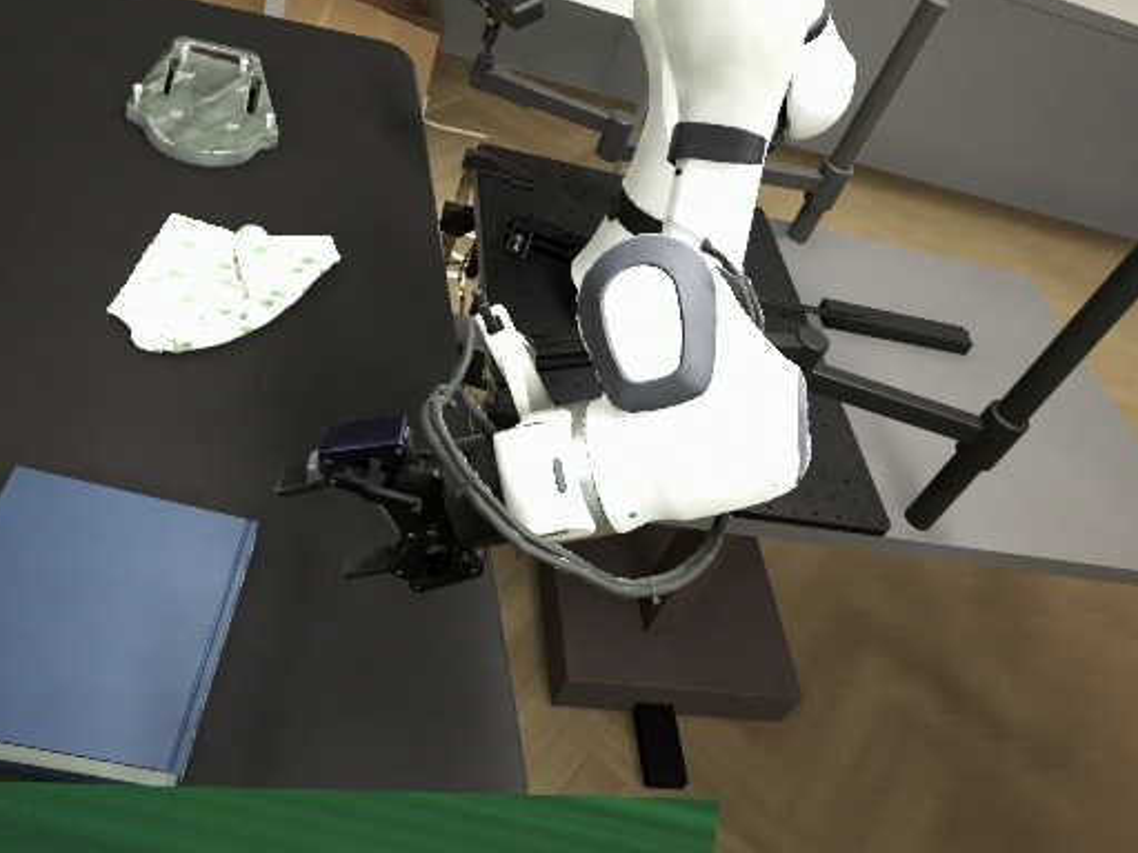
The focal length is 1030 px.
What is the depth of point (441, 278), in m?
1.299
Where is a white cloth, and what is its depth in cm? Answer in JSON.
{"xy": [207, 298], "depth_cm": 112.1}
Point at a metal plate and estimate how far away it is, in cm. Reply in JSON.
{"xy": [196, 94], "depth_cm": 137.7}
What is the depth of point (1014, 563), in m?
1.279
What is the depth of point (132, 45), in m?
1.448
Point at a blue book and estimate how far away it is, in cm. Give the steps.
Pixel: (63, 636)
Edges: (30, 772), (98, 484)
Size in pixels = √((98 - 30)² + (772 - 484)²) = 296 px
Physical size ≈ 23.7 cm
Depth = focal length · physical size / size in pixels = 1030 · 23.7 / 296 = 82.5 cm
